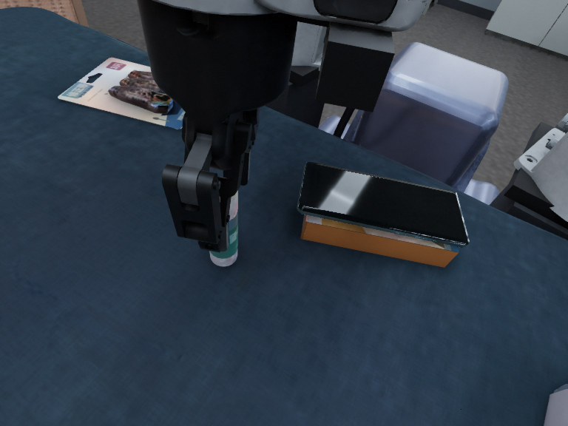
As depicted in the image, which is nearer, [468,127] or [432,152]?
[468,127]

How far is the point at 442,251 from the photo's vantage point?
0.318 m

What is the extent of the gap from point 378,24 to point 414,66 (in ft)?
1.675

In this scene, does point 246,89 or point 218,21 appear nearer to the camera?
point 218,21

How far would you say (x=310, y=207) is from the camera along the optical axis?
315mm

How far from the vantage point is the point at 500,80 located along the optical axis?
1.904 ft

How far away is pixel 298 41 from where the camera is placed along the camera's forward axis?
0.517m

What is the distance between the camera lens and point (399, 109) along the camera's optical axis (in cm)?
55.3

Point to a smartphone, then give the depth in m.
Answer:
[367, 194], 0.337 m

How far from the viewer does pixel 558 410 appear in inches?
9.72

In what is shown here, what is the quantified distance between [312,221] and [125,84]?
329mm

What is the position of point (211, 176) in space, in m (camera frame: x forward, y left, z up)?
(0.160, 0.035, 0.018)

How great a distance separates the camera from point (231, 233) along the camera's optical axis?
270 mm

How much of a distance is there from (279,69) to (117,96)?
35.7 centimetres

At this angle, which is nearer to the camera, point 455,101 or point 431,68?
point 455,101

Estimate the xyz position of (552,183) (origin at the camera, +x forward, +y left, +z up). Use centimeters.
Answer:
(40.2, -32.4, 3.5)

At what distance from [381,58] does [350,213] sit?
20.3 cm

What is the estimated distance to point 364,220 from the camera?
314 millimetres
